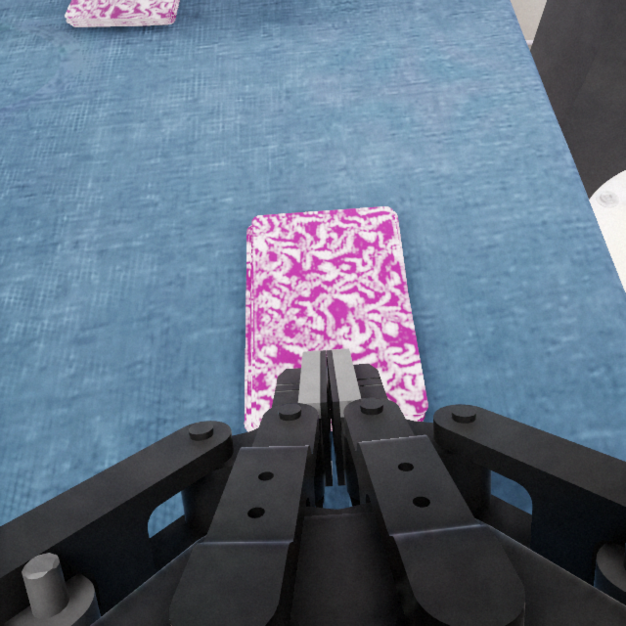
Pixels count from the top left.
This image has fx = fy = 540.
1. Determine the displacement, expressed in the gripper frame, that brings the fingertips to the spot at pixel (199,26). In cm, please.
Left by 6.5 centimetres, then up by 12.9 centimetres, then forward by 18.2 centimetres.
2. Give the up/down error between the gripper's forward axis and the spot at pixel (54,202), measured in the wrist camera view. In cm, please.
Up by 4.3 centimetres.
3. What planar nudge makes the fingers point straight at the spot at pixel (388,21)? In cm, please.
Right by 3.6 centimetres, then up by 13.1 centimetres.
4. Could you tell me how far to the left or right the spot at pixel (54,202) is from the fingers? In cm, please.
Left by 11.7 centimetres.
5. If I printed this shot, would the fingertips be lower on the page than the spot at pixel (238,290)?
Yes.
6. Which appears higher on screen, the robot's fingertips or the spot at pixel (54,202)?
The spot at pixel (54,202).
